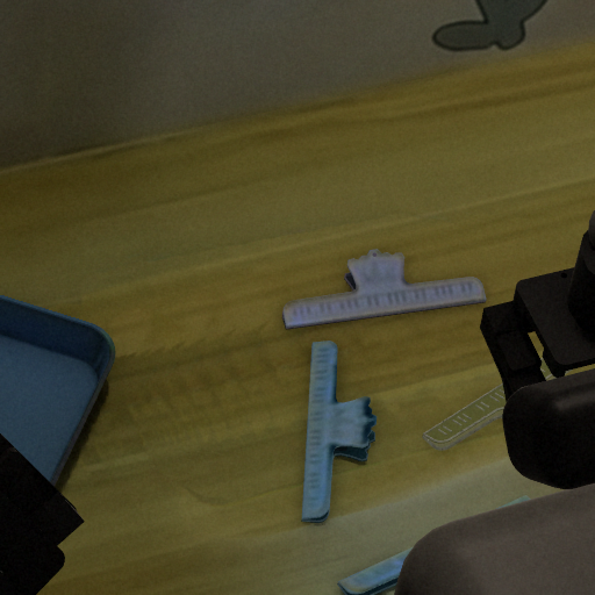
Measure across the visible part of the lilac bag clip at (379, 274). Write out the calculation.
True size ≈ 4.9 cm
Endpoints: (376, 248), (385, 316)
Size in pixels = √((385 - 376)² + (316 - 248)²) = 69 px
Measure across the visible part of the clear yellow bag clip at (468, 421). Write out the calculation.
True size ≈ 1.9 cm
Endpoints: (461, 409), (475, 432)
Size in pixels = √((475 - 461)² + (432 - 409)²) = 27 px
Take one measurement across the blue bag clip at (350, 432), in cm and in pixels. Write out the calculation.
True size ≈ 4.6 cm
Endpoints: (306, 430), (375, 434)
Size in pixels = √((375 - 306)² + (434 - 430)²) = 69 px
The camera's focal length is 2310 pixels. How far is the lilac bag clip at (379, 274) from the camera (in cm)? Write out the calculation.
Depth = focal length · true size / size in pixels = 2310 · 4.9 / 69 = 164.0 cm
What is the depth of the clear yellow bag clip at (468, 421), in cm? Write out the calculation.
Depth = focal length · true size / size in pixels = 2310 · 1.9 / 27 = 162.6 cm
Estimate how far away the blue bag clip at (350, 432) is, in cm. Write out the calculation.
Depth = focal length · true size / size in pixels = 2310 · 4.6 / 69 = 154.0 cm
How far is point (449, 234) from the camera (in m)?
1.664
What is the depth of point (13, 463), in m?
0.988
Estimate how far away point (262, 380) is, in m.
1.564
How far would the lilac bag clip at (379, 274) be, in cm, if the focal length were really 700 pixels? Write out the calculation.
Depth = focal length · true size / size in pixels = 700 · 4.9 / 69 = 49.7 cm
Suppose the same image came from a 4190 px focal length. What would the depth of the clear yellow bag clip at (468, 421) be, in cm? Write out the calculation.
Depth = focal length · true size / size in pixels = 4190 · 1.9 / 27 = 294.9 cm
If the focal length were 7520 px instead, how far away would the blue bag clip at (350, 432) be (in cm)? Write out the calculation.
Depth = focal length · true size / size in pixels = 7520 · 4.6 / 69 = 501.3 cm
